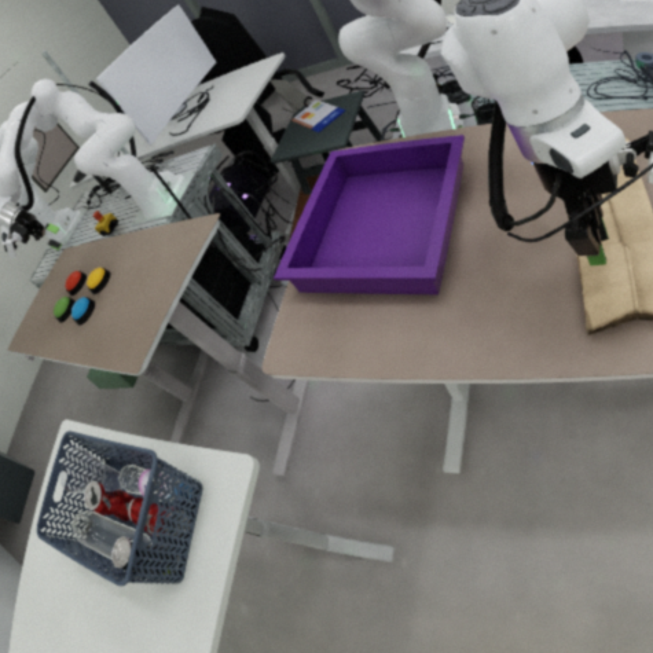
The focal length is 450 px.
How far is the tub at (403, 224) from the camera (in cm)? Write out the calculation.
True span ≈ 29.8 cm
Edge pixels: (302, 211), (454, 215)
Span in pixels = √((454 − 302)² + (215 − 211)²) = 152 px
Distance from the camera = focal length × true span ÷ span in pixels = 450 × 29.8 ÷ 152 = 88.2 cm
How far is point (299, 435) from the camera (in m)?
1.657
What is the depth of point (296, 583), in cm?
131.1
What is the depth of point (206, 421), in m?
1.851
